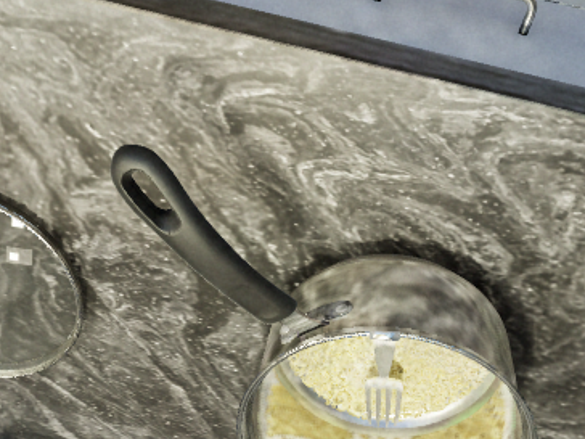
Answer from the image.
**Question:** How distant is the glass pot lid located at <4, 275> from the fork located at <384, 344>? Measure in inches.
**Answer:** Just about 10.4 inches.

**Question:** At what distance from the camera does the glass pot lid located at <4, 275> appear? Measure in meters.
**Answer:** Depth: 0.569 meters.

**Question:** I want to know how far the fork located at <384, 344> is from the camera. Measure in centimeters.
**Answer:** About 48.7 centimeters.

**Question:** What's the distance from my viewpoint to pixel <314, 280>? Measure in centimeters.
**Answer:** Roughly 53.9 centimeters from the viewpoint.

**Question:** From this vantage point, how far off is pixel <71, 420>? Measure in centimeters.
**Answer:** Around 67.8 centimeters.

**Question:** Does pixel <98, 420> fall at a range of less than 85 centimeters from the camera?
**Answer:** yes

